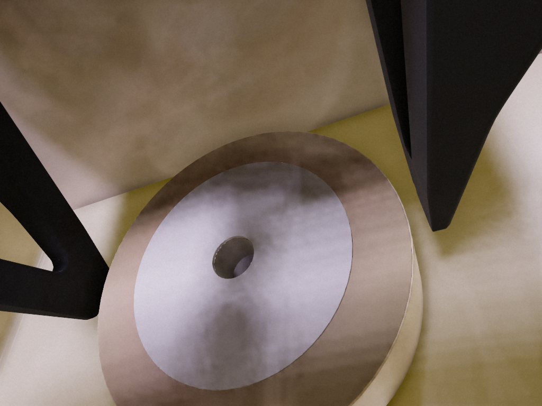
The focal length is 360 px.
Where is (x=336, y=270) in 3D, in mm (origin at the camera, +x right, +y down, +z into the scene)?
(13, 13, 72)

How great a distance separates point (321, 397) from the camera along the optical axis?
61 mm

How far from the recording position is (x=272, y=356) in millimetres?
68

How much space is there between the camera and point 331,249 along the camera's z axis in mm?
75

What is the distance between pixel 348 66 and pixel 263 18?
3.0 centimetres

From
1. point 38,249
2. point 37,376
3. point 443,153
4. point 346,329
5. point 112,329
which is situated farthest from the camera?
point 38,249

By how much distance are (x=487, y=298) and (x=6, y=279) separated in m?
0.11

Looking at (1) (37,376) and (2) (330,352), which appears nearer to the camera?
(2) (330,352)

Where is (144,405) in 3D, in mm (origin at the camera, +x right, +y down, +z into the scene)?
(-25, 41, 73)

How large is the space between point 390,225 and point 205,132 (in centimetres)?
8.0

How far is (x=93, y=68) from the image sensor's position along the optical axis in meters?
0.11

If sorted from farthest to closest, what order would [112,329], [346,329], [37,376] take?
[37,376] → [112,329] → [346,329]

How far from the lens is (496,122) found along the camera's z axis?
0.336ft

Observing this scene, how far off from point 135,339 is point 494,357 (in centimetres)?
7.7

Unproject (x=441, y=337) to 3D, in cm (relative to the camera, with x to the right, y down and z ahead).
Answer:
(3.7, 3.0, 7.9)

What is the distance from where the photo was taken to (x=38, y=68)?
0.11 m

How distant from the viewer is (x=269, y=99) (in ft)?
0.39

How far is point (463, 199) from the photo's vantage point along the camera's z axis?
0.309ft

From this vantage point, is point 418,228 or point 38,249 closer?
point 418,228

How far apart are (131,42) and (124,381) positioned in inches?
3.43

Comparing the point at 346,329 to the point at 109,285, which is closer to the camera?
the point at 346,329

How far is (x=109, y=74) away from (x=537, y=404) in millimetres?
131

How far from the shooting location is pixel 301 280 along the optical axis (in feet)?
0.24
